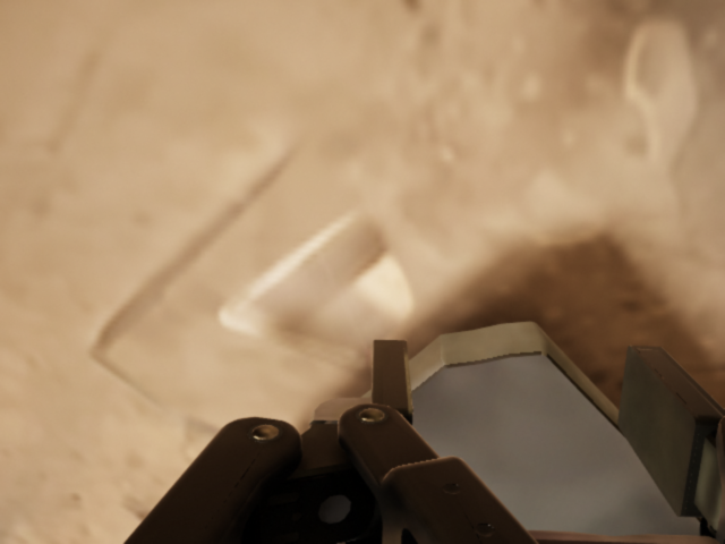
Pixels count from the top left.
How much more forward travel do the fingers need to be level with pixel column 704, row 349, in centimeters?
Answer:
Approx. 7.4 cm.
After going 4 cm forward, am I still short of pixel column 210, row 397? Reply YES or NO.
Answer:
YES
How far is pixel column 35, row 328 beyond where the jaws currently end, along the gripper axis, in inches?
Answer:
2.9 in ahead.
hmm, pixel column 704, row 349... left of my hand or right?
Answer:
For pixel column 704, row 349, it's right.
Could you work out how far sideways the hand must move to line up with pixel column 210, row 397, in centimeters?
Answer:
It's 9.9 cm to the left.
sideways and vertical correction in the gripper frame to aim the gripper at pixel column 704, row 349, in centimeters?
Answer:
Go 8.5 cm to the right and 2.4 cm down.
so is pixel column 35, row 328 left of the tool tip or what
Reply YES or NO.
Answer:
YES
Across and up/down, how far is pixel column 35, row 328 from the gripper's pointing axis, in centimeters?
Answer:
The sideways and vertical offset from the gripper's axis to pixel column 35, row 328 is 16.0 cm to the left and 1.9 cm down.
